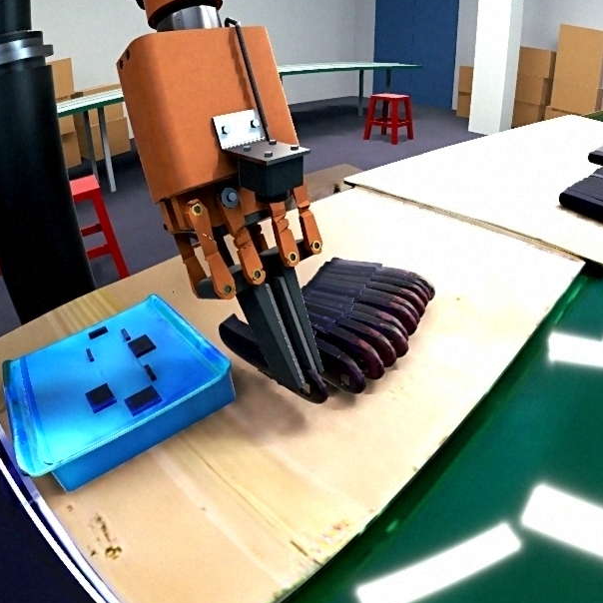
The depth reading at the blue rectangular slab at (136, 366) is 12 inches.
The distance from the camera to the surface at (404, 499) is 9 inches.
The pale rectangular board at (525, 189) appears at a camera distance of 24 inches.
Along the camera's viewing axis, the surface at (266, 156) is 7 inches out.
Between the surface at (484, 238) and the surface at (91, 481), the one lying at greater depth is the surface at (484, 238).
